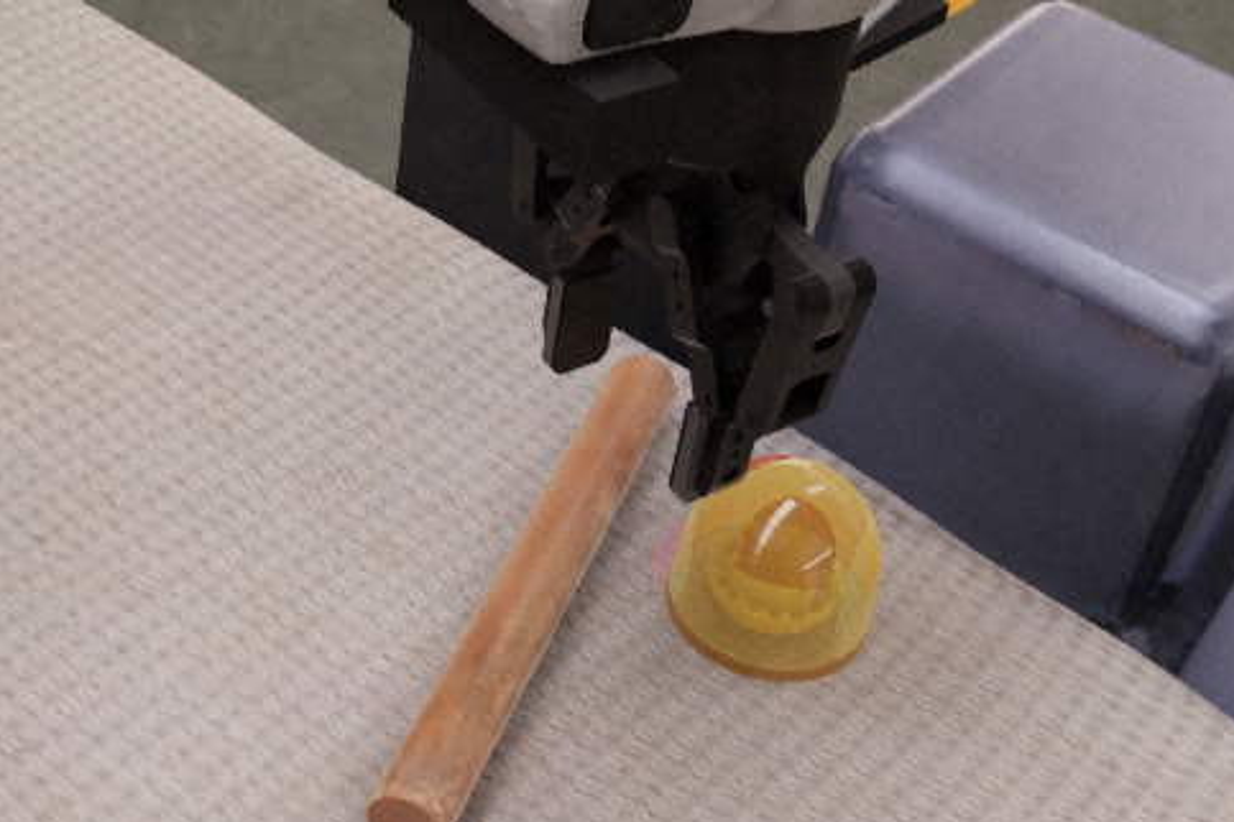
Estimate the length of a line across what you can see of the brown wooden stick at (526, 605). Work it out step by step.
Real size ≈ 2.6 cm
Endpoints: (490, 585), (557, 622)
Size in pixels = sqrt((557 - 490)^2 + (622 - 585)^2) = 77 px
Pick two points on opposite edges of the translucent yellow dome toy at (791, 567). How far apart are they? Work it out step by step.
Real size ≈ 7.6 cm
Endpoints: (692, 646), (868, 507)
Size in pixels = sqrt((868 - 692)^2 + (646 - 507)^2) = 224 px
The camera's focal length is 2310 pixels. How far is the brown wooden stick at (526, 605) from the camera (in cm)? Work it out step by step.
Depth = focal length * real size / size in pixels = 2310 * 2.6 / 77 = 78.0 cm
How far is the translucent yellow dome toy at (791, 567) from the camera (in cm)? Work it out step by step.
Depth = focal length * real size / size in pixels = 2310 * 7.6 / 224 = 78.4 cm
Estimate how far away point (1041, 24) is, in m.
1.075
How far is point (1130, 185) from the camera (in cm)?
98.3
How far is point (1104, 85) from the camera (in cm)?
104.1
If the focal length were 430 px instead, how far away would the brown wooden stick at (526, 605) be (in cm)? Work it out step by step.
Depth = focal length * real size / size in pixels = 430 * 2.6 / 77 = 14.5 cm
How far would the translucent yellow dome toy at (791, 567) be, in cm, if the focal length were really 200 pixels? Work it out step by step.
Depth = focal length * real size / size in pixels = 200 * 7.6 / 224 = 6.8 cm
